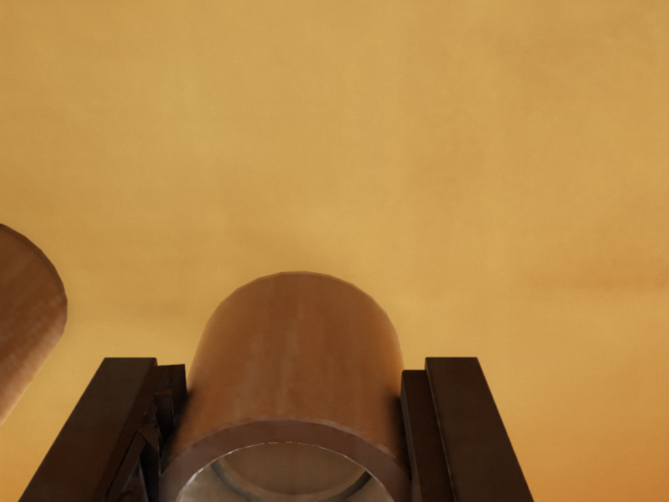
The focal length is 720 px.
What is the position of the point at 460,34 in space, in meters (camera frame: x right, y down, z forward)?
(0.020, -0.034, 0.113)

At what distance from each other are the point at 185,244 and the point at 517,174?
59 millimetres

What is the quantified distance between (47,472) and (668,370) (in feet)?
0.372

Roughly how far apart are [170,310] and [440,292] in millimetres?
50

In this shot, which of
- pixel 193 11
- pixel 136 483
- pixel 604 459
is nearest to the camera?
pixel 136 483

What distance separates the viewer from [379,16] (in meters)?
0.112

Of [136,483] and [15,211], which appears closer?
[136,483]

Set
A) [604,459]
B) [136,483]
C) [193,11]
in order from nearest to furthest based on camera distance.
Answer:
1. [136,483]
2. [193,11]
3. [604,459]

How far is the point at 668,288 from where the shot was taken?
0.427ft

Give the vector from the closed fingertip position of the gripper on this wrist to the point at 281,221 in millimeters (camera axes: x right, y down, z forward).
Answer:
(-4, -32, 32)

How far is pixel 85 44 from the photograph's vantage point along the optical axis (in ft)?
0.374

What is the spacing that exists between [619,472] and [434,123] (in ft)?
0.273

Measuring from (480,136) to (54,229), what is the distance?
75 mm

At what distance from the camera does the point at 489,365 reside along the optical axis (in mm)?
137

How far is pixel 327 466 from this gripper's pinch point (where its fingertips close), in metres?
0.016

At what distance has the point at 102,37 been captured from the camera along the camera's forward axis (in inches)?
4.47

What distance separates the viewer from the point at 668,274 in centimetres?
12.9

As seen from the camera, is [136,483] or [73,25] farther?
[73,25]

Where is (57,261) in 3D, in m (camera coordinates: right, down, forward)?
(-0.050, 0.002, 0.129)

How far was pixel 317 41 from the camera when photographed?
4.48 inches

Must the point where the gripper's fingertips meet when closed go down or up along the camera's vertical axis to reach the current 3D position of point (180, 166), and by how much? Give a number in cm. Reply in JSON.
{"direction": "up", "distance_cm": 4.1}

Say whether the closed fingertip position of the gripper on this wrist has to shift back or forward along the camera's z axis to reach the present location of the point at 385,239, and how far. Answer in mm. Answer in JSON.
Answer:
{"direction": "forward", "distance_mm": 33}

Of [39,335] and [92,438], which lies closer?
[92,438]

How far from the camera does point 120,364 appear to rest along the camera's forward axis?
0.288 feet

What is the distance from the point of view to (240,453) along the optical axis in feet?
0.353

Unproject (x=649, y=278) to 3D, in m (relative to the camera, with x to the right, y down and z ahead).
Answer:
(0.057, 0.005, 0.129)

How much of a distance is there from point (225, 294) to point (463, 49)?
0.059m
